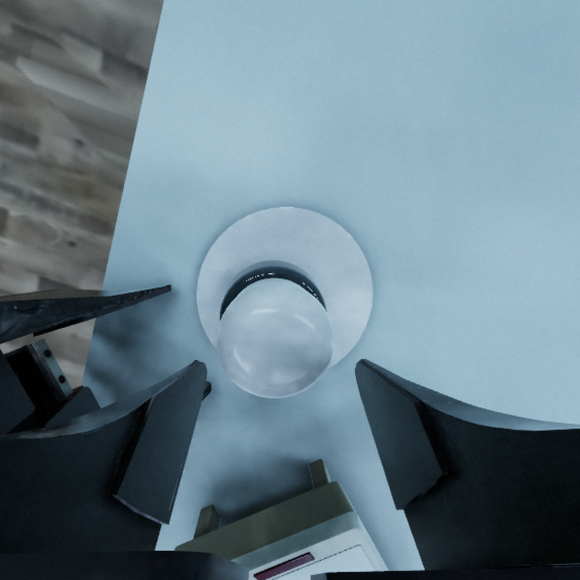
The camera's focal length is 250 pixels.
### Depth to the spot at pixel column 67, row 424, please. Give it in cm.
6.3 cm or so.

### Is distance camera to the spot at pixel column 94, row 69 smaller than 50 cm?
nope

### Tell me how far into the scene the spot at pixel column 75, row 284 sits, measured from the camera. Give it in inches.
That's 34.4 in.

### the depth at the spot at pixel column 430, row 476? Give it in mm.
Estimated at 76 mm.

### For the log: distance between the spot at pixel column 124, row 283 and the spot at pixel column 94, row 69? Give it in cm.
My estimate is 105.4 cm.

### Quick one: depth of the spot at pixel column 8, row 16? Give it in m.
0.732 m.

